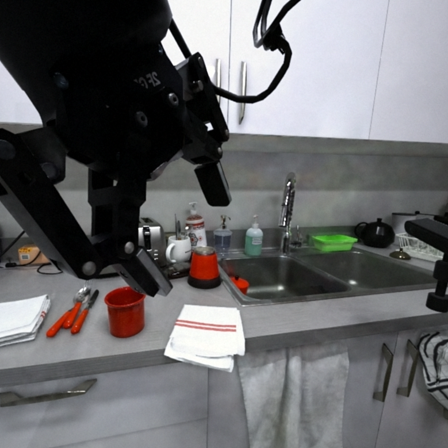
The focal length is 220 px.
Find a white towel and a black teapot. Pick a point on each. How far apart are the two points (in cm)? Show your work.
White towel: pixel (203, 343), depth ≈ 44.8 cm
Black teapot: pixel (385, 236), depth ≈ 112.2 cm
Offset across the image ≈ 99.9 cm
Depth offset = 112.2 - 44.8 = 67.4 cm
Total distance = sqrt(offset across the image^2 + depth offset^2) = sqrt(99.9^2 + 67.4^2) = 120.5 cm
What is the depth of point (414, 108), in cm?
80.2
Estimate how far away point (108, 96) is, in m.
0.091
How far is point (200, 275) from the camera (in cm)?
69.6
